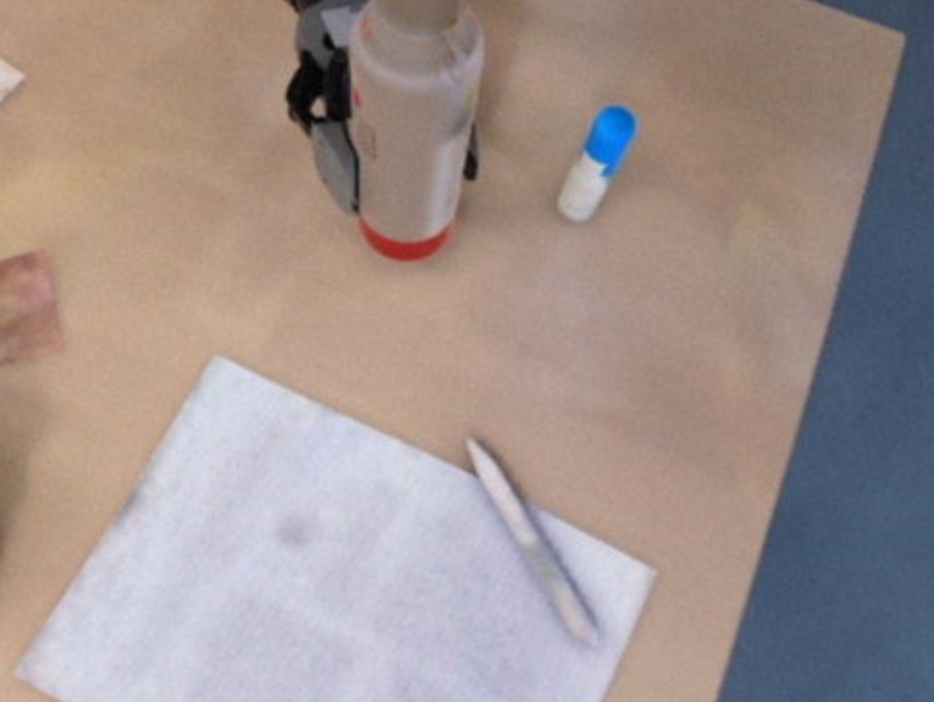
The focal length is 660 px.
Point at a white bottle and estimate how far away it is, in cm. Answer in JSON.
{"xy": [438, 55], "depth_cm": 28.3}
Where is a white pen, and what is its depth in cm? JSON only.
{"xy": [482, 468], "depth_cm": 39.4}
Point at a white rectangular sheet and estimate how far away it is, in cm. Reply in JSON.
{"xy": [262, 524], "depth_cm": 39.0}
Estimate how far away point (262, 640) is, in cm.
37.1
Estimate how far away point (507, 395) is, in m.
0.423
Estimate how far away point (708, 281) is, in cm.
45.3
